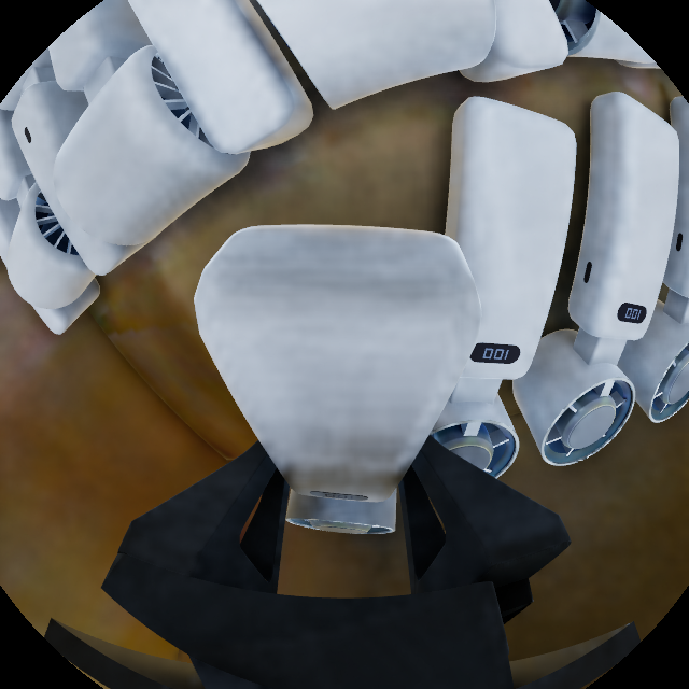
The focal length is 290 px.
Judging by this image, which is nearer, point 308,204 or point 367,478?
point 367,478

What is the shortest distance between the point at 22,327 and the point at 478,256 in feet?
0.78

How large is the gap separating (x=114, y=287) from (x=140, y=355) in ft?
0.18

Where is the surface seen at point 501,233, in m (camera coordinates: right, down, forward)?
(0.047, -0.033, 0.073)

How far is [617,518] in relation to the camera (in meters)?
0.09

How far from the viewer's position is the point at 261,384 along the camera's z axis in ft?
0.14

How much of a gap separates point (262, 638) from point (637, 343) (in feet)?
0.60

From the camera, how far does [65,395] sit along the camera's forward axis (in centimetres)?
11.9

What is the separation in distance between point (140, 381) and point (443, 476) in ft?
0.71

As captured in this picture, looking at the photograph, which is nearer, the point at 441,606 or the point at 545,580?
the point at 441,606

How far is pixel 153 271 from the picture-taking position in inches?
5.02

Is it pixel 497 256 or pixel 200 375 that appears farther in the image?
pixel 200 375

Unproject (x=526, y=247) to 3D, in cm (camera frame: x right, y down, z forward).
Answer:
(5.7, -3.0, 7.4)

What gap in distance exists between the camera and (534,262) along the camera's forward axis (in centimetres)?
7.6

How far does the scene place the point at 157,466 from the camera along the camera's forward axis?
0.570 feet

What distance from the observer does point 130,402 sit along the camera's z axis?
0.555 feet

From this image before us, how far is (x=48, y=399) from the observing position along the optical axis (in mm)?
107
